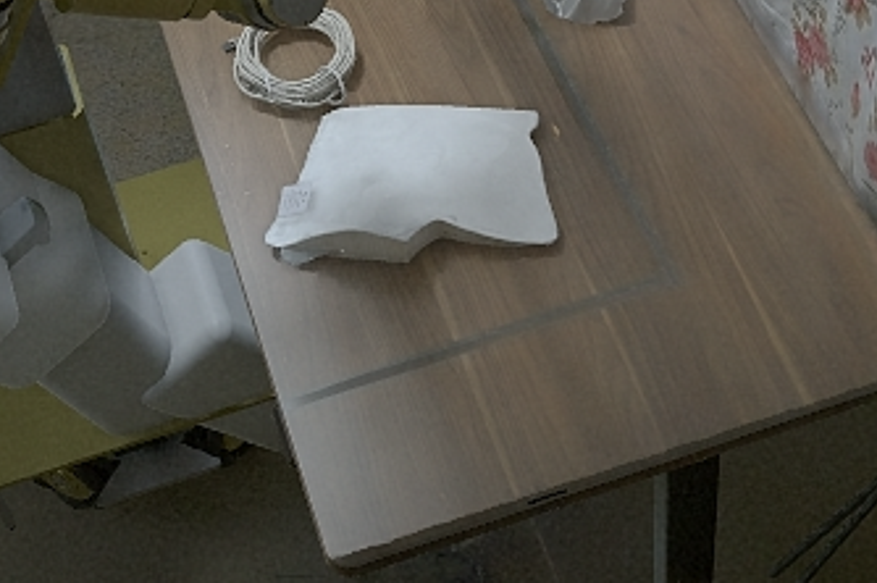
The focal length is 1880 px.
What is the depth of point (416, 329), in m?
2.20
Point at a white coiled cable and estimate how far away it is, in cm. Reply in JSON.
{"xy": [250, 61], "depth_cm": 248.9}
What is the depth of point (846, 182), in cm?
230.3
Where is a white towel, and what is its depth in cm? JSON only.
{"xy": [403, 182], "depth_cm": 227.4}
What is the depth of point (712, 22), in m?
2.49
